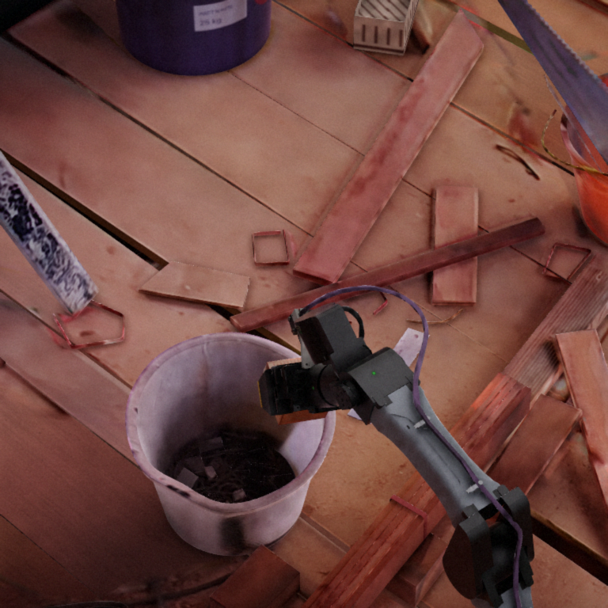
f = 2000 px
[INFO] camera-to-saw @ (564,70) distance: 3.15 meters.
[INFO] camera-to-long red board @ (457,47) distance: 3.49 meters.
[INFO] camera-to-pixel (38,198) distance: 3.26 meters.
